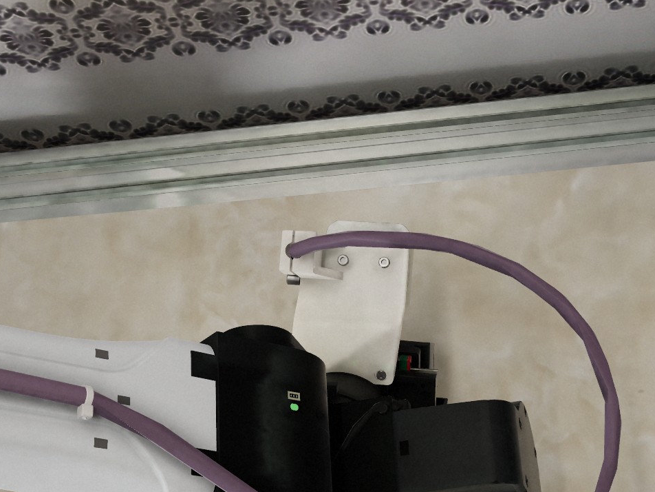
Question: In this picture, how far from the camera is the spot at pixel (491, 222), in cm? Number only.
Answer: 84.3

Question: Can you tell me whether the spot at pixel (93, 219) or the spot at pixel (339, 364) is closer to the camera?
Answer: spot at pixel (339, 364)

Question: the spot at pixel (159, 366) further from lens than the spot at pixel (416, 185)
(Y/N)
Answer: N

